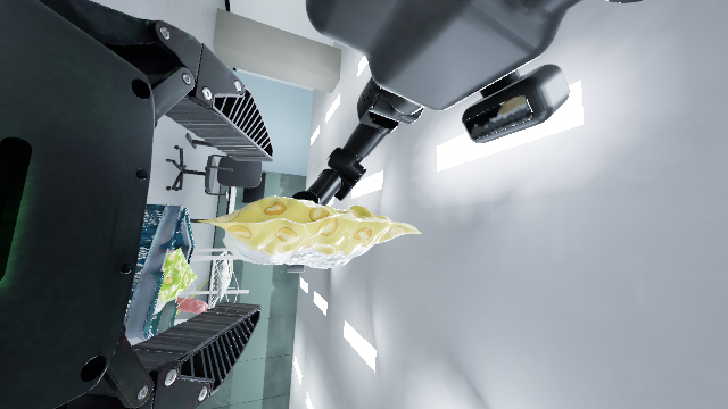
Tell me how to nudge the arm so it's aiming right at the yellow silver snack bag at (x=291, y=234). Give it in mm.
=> Right by 8 millimetres; down by 2 millimetres
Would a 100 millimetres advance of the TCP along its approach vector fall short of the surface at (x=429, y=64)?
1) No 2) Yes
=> 2
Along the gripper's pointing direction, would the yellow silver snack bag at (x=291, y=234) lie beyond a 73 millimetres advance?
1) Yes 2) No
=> 2
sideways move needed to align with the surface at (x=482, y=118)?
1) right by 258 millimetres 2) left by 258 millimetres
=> 1
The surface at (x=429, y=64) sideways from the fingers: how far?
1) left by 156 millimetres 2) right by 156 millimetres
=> 2
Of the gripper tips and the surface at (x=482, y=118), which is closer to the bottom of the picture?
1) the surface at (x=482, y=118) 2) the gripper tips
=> 2
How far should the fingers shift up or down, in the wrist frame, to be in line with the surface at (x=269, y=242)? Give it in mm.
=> Down by 9 millimetres
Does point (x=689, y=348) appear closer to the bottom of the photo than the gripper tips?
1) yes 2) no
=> 1
